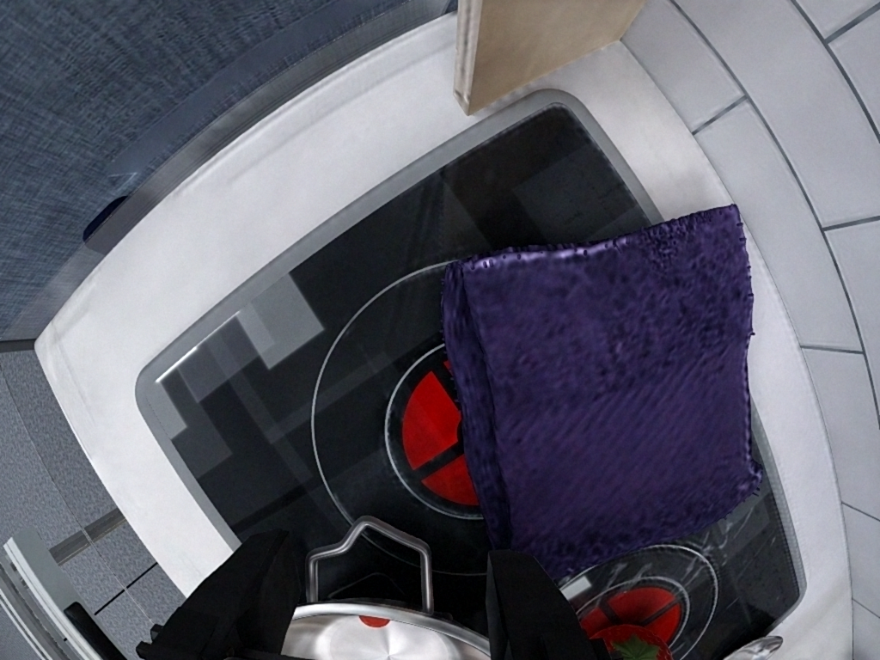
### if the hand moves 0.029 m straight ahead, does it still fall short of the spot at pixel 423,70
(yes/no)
yes

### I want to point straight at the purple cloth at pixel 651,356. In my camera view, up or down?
up

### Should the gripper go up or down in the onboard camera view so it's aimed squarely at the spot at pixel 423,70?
up

